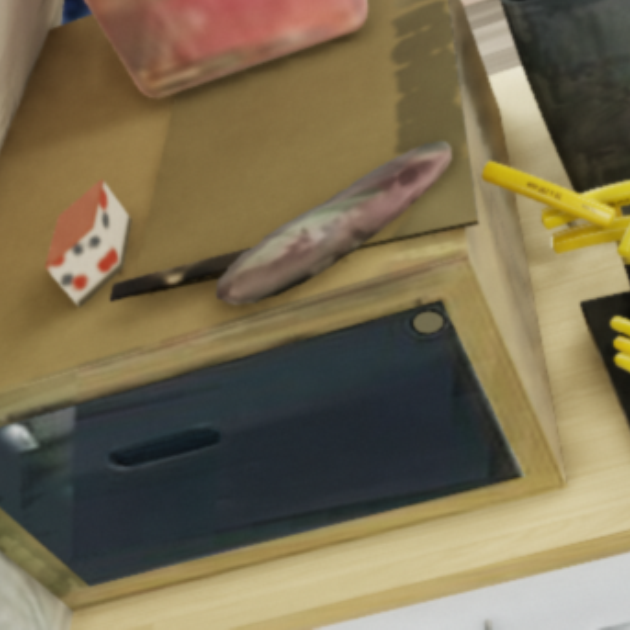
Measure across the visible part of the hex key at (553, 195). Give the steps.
Real size ≈ 13.3 cm
Edge pixels: (483, 168), (615, 219)
Size in the image = √((615 − 483)² + (219 − 168)²) = 142 px
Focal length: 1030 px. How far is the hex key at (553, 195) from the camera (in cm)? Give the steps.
Depth = focal length × real size / size in the image = 1030 × 13.3 / 142 = 96.5 cm
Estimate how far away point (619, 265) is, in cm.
118.9
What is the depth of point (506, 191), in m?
1.226
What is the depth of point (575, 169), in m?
1.157
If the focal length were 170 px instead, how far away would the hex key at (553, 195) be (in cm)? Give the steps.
Depth = focal length × real size / size in the image = 170 × 13.3 / 142 = 15.9 cm
